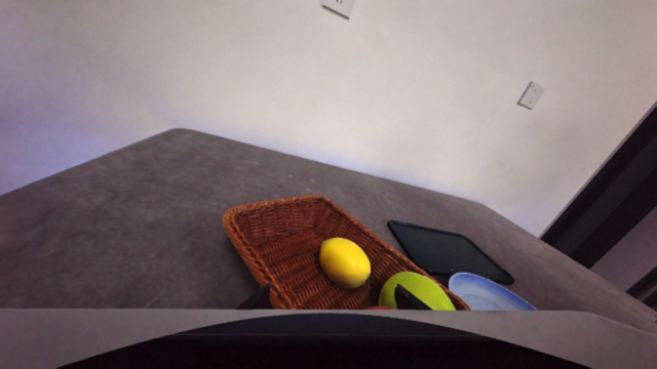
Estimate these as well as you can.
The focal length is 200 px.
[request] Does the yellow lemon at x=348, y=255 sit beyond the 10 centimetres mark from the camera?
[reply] Yep
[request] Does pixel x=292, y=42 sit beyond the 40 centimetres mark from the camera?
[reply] Yep
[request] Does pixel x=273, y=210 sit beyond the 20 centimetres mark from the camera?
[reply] Yep
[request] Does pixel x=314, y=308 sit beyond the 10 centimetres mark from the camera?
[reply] Yep
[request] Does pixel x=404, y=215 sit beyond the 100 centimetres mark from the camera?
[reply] Nope
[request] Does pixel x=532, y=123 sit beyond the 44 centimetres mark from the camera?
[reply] Yep
